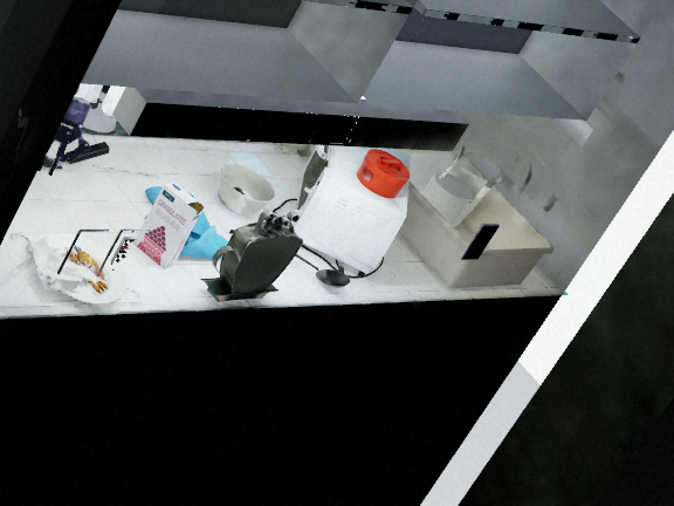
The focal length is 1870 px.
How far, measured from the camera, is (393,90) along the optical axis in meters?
4.093

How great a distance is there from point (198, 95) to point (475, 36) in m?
1.076

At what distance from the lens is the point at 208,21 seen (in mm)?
3910

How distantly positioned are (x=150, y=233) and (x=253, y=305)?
283mm

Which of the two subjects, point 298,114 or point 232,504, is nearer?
point 298,114

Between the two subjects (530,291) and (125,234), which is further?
(530,291)

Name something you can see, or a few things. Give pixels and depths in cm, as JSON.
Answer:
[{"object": "bowl", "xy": [234, 180], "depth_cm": 457.1}, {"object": "red container", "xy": [379, 164], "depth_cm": 446.8}, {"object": "black serving spoon", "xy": [338, 277], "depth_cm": 443.8}]

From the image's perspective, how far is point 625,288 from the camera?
489.5 cm

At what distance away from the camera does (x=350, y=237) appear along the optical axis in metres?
4.477

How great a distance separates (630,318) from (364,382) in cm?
73.4

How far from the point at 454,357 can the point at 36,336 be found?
1.443 metres

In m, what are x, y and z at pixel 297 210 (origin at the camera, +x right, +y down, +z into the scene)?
(-0.094, -0.102, 4.487)

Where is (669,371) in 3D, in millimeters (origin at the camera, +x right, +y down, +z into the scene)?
(858, 306, 4802)

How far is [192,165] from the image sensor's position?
4.593 metres

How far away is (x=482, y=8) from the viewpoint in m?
4.035

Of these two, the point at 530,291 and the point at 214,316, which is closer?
the point at 214,316

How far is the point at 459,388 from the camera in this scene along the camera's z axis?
5048 millimetres

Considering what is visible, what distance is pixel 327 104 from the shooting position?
154.26 inches
